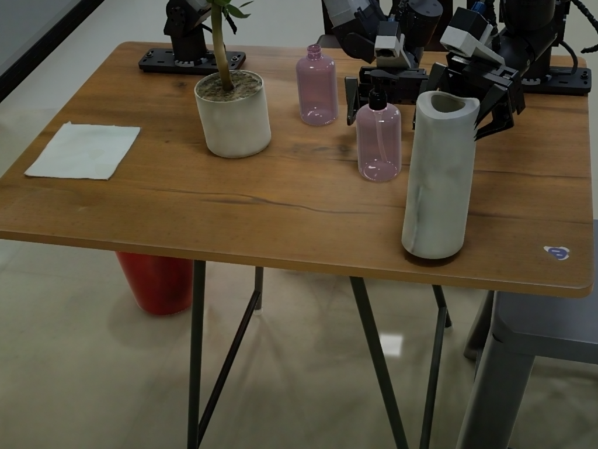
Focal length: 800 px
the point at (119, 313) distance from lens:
6.8 ft
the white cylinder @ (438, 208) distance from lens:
3.2 ft
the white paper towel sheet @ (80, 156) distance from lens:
4.3 ft
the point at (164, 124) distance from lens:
4.5 ft
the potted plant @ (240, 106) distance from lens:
4.0 ft
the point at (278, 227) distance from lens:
3.7 ft
